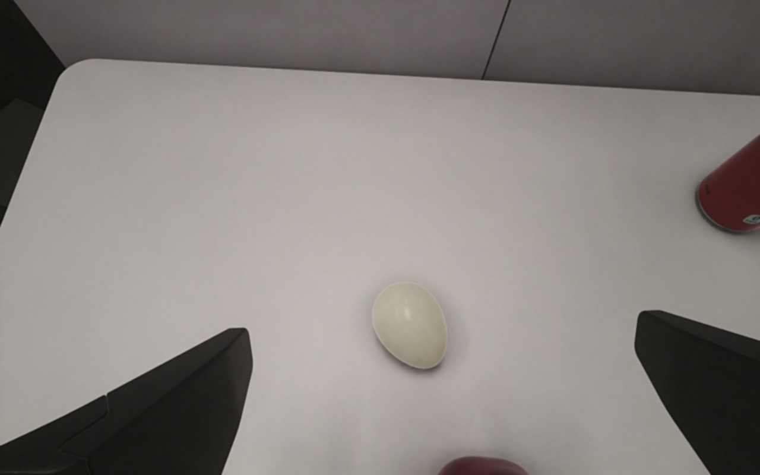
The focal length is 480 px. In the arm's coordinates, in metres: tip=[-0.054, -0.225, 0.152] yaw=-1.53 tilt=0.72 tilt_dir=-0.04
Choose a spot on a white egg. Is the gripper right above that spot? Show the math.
White egg: pixel (409, 325)
Spot straight below the gripper: (386, 412)
Offset right in the image ~ 0.014 m
Offset up in the image ~ 0.050 m
Image right, in the arm's axes = (cos(yaw), sin(yaw)) = (cos(-1.53), sin(-1.53)) = (0.041, -0.999)
Image up, in the arm's axes = (-sin(yaw), cos(yaw)) = (0.999, 0.041)
Move = offset right * image right + offset up * image up = 0.014 * (0.041, -0.999) + 0.050 * (0.999, 0.041) = (0.051, -0.012) m
Goal = tip + move = (-0.054, -0.225) + (0.051, -0.012) = (-0.003, -0.237) m
Length of the move = sqrt(0.051**2 + (-0.012)**2) = 0.052 m
Lined up (within 0.02 m)? 0.052 >= 0.02, so no
